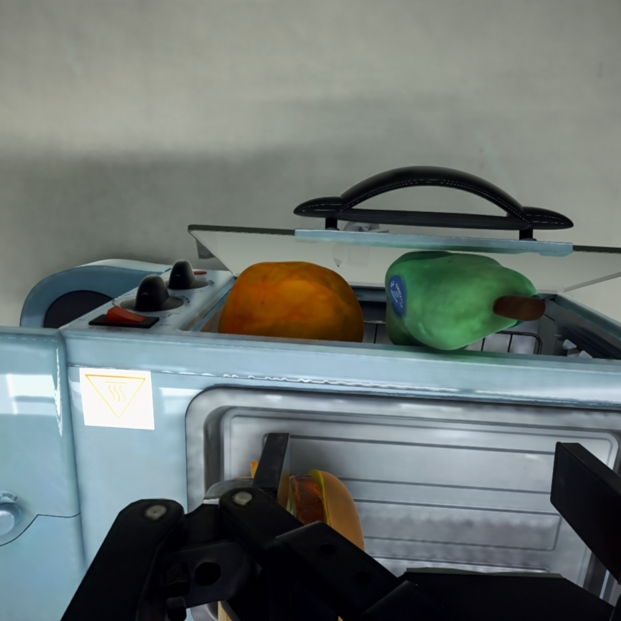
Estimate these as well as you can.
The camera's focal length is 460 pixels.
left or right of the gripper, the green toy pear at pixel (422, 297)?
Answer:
Right, no doubt.
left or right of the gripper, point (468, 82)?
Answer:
Right, no doubt.
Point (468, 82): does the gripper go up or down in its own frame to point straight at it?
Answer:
Shift up.
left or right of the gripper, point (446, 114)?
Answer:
Right, no doubt.
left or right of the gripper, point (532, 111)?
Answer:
Right, no doubt.
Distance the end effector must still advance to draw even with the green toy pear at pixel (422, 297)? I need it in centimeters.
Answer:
5.5 cm or so.
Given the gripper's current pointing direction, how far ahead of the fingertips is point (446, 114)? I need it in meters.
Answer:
0.241 m ahead.
